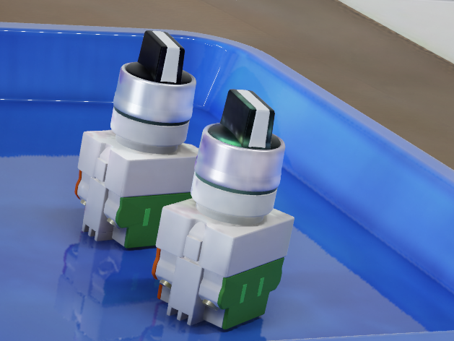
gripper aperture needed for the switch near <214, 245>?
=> 3.7 cm
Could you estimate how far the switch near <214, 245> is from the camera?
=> 54.9 cm
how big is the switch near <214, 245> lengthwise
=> 7.7 cm
